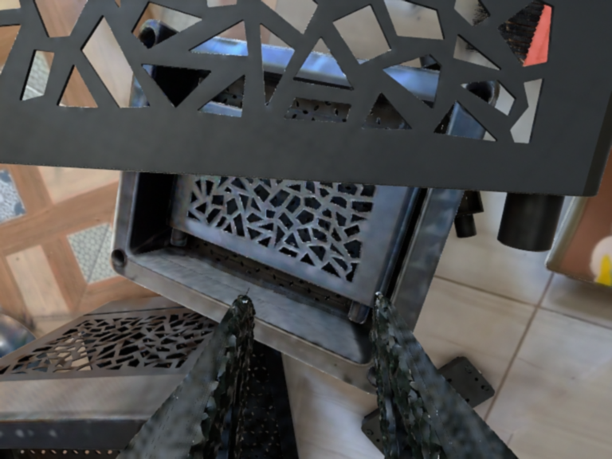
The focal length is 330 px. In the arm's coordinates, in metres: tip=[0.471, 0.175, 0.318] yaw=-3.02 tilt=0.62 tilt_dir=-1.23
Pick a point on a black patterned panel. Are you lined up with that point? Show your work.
Black patterned panel: at (553, 163)
Going straight down, the gripper lands at: (342, 215)
Gap right in the picture: about 0.086 m
Gap up in the picture: about 0.049 m
Picture right, in the arm's axes = (cos(yaw), sin(yaw)) = (cos(-3.02), sin(-3.02)) = (-0.993, -0.121)
Picture up, in the arm's axes = (-sin(yaw), cos(yaw)) = (0.121, -0.993)
Move = gap right * picture right + gap up * picture up = 0.086 * (-0.993, -0.121) + 0.049 * (0.121, -0.993) = (-0.079, -0.059) m
Target = tip + move = (0.471, 0.175) + (-0.079, -0.059) = (0.392, 0.116) m
Distance to move = sqrt((-0.079)^2 + (-0.059)^2) = 0.099 m
Lined up (within 0.02 m)? 0.099 >= 0.02, so no
